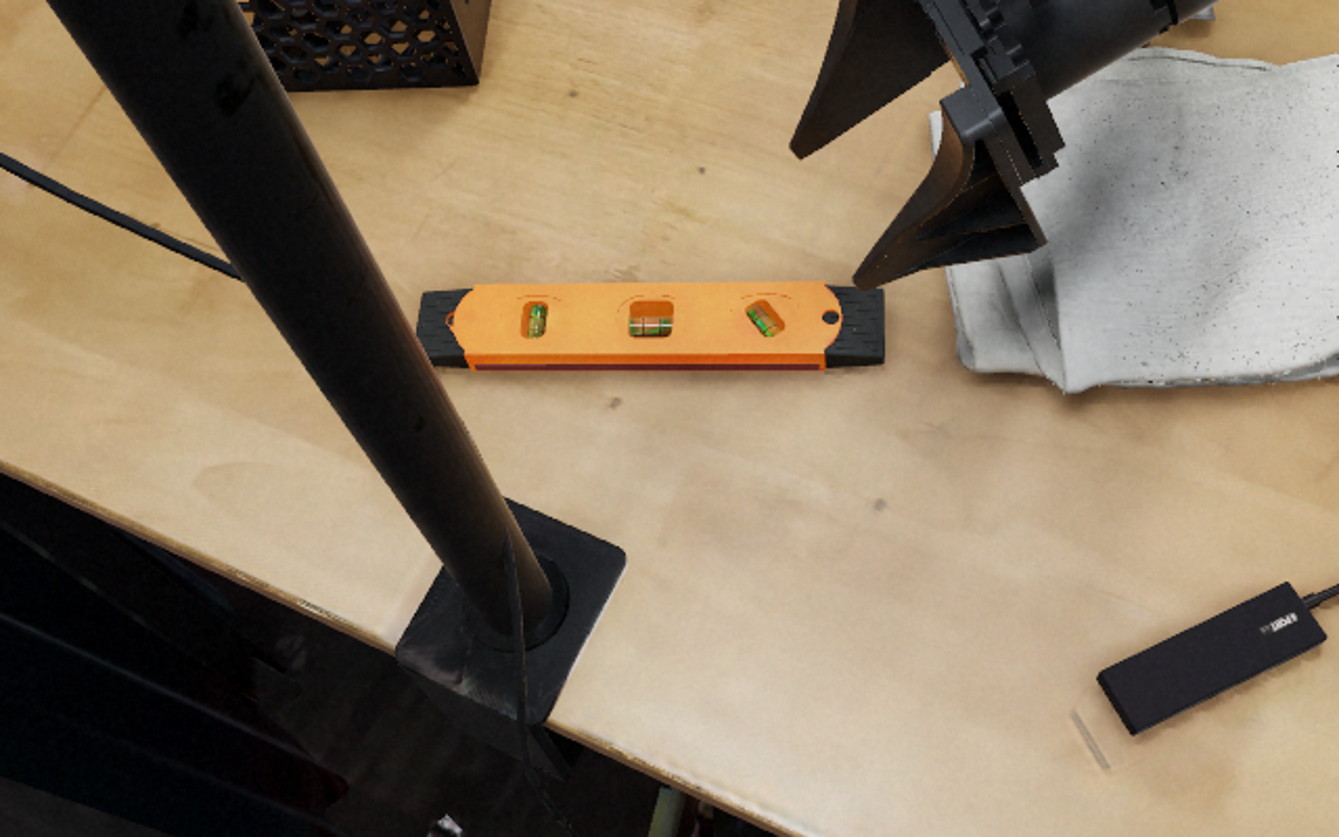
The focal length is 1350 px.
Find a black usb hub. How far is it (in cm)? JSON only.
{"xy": [1254, 637], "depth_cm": 56.8}
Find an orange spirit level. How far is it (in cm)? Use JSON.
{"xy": [593, 329], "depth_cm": 66.4}
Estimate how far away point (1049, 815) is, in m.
0.556
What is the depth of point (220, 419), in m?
0.686
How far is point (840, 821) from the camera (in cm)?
56.4
